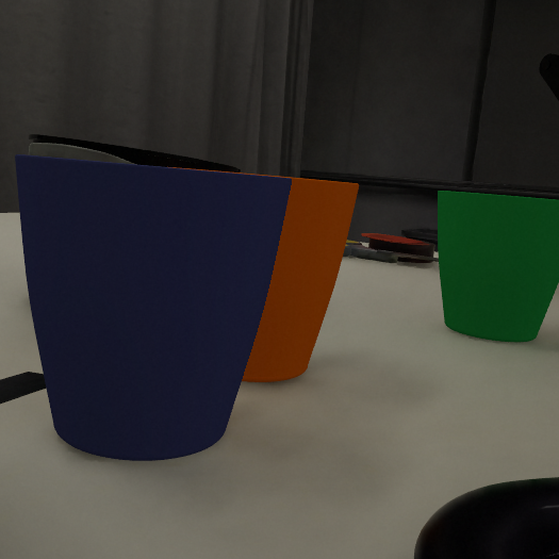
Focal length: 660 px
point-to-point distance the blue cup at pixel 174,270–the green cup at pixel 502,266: 24 cm
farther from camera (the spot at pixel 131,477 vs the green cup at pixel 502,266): the green cup at pixel 502,266
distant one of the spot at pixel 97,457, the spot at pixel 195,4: the spot at pixel 195,4
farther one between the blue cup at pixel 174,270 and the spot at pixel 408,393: the spot at pixel 408,393
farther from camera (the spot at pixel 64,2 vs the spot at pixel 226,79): the spot at pixel 226,79
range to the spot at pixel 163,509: 16 cm
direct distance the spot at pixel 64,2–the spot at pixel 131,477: 146 cm
